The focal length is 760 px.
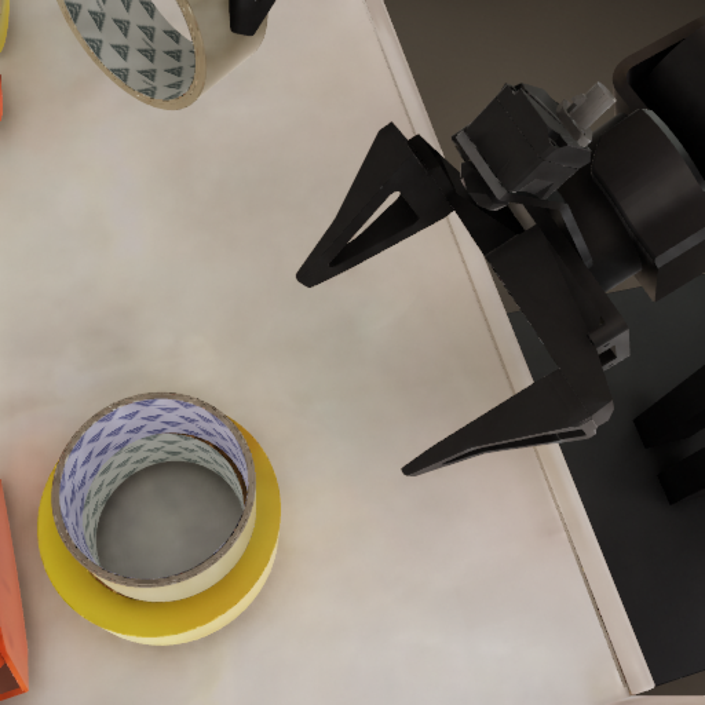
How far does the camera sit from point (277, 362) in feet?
1.453

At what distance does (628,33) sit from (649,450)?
4.213 ft

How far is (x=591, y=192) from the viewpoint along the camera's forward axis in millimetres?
277

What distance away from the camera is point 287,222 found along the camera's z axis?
0.485 meters

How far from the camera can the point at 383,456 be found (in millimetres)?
426

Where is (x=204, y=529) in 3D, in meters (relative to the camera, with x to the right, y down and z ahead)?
(-0.078, 0.093, 0.398)

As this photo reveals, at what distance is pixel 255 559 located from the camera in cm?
35.0

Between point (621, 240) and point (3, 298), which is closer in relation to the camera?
point (621, 240)

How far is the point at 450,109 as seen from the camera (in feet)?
5.935

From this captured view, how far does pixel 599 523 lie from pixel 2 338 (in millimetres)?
963

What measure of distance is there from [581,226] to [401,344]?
0.191 metres

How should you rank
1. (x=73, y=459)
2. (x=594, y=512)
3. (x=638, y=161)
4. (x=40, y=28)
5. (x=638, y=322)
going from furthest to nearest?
(x=638, y=322) → (x=594, y=512) → (x=40, y=28) → (x=73, y=459) → (x=638, y=161)

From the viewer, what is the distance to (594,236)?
0.278m

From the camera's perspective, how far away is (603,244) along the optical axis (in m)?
0.279

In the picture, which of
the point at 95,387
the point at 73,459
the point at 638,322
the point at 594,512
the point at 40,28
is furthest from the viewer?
the point at 638,322

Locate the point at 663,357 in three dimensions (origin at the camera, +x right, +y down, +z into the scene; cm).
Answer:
(52.8, 0.8, 129.2)

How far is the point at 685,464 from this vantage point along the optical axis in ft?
3.683

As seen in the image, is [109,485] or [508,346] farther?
[508,346]

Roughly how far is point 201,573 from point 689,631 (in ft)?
3.338

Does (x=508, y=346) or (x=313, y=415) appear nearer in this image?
(x=313, y=415)

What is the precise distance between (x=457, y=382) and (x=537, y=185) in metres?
0.237

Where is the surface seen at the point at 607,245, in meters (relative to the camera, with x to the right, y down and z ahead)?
(0.094, -0.039, 0.280)

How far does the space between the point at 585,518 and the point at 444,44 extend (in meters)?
1.710
